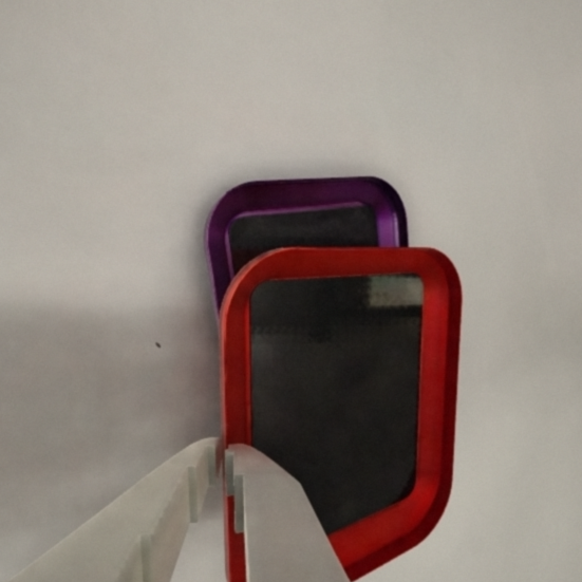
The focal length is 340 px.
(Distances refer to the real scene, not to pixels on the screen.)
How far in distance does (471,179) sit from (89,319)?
189mm

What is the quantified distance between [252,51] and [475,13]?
12.9 cm

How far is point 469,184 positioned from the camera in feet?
0.590

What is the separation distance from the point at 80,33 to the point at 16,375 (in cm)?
9.9

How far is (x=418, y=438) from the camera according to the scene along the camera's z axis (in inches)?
5.24

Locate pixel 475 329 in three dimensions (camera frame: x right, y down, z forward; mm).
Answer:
(107, 22, 196)

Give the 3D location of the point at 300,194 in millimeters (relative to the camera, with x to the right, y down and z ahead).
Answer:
(4, -37, 129)

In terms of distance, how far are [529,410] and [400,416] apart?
0.168m

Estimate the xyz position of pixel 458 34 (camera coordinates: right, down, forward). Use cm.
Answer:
(8.2, -12.6, 16.4)

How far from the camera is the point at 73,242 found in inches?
3.97

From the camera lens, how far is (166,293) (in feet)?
0.376

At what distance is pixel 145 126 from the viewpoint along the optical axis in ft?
0.348

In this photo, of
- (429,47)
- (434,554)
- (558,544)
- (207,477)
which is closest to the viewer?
(207,477)

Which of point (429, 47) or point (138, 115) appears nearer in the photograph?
point (138, 115)

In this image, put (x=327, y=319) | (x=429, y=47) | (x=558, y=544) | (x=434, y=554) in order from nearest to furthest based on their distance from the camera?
(x=327, y=319) < (x=429, y=47) < (x=434, y=554) < (x=558, y=544)

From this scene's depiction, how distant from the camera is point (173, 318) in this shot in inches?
4.59

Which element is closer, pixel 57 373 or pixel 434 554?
pixel 57 373

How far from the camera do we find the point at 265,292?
9.6 cm

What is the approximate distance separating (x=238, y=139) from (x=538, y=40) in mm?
200

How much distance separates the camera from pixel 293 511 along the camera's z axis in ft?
0.202

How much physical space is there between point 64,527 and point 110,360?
54mm

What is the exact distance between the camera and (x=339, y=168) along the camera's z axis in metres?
0.141

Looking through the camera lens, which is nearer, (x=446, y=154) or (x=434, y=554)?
(x=446, y=154)
